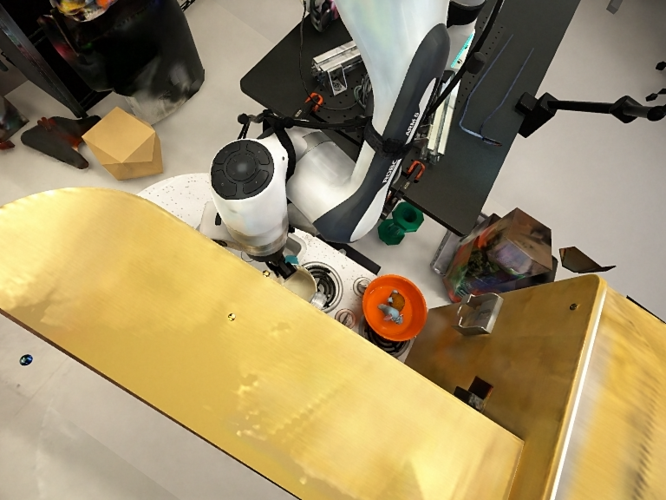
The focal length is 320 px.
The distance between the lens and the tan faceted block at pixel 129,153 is 1.191m.
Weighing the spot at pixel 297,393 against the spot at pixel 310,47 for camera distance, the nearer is the spot at pixel 297,393.
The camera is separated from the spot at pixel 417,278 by 1.474m.
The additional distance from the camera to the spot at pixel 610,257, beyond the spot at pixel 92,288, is 1.414m.
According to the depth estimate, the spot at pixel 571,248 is 1.039m from the camera.
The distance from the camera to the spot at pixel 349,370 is 0.346m.
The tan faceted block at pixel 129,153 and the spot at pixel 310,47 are 0.841m apart.
